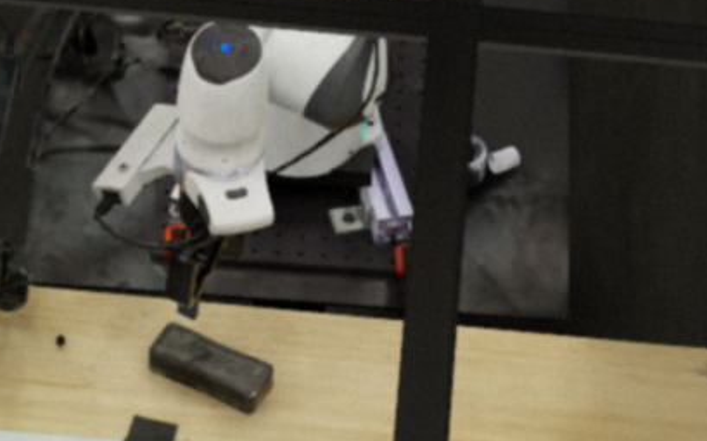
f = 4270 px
Along the camera's viewing axis, the dark grey eraser located at (215, 377) is four hundred forty-three centimetres out.
The 3D distance between the surface at (394, 338) and the dark grey eraser located at (215, 377) comes to twenty-one centimetres.
Relative to the camera, the surface at (256, 424) sits at a depth of four hundred forty-three centimetres.
From where the picture was taken, the surface at (11, 272) is about four hundred thirty-nine centimetres away.
Between the surface at (588, 246) and the surface at (94, 284), the one lying at greater depth is the surface at (588, 246).
From the viewpoint of this photo, the surface at (394, 338) is four hundred fifty-two centimetres away.
The surface at (102, 256) has a depth from the camera of four hundred sixty-three centimetres.
